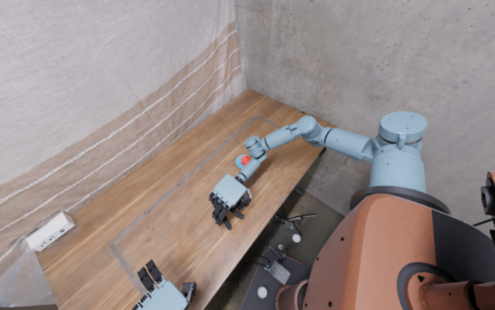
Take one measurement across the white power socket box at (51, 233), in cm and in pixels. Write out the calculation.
Real size ≈ 8.3 cm
Endpoints: (44, 224), (56, 240)
Size in pixels = √((56 − 44)² + (240 − 224)²) = 20 px
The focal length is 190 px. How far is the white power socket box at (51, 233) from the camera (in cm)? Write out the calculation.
Distance = focal length × real size / size in pixels = 190 × 8.3 / 20 = 78.9 cm
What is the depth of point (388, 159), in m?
0.44
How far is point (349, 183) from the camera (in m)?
1.42
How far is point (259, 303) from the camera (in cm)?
112.6
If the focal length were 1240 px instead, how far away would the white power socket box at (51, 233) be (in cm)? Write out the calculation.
Distance = focal length × real size / size in pixels = 1240 × 8.3 / 20 = 514.6 cm
